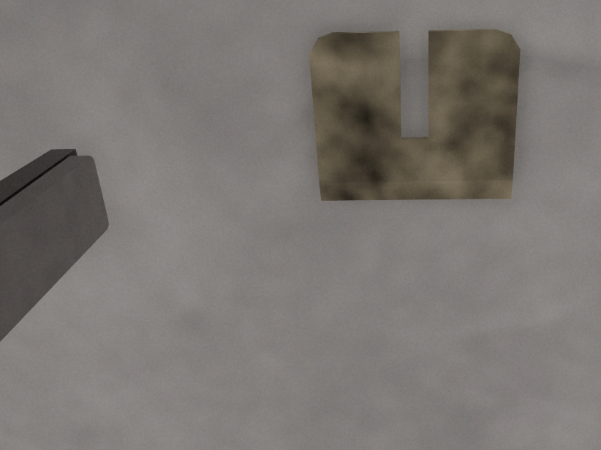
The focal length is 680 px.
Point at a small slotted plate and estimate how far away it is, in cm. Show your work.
Pixel: (387, 169)
Opposite edges: (313, 117), (516, 113)
Size in the image = sqrt((516 - 313)**2 + (117 - 113)**2) = 203 px
Physical size ~ 4.4 cm
Depth = focal length * physical size / size in the image = 680 * 4.4 / 203 = 14.7 cm
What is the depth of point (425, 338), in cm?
17.5
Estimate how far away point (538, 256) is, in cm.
16.4
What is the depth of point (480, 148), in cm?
15.0
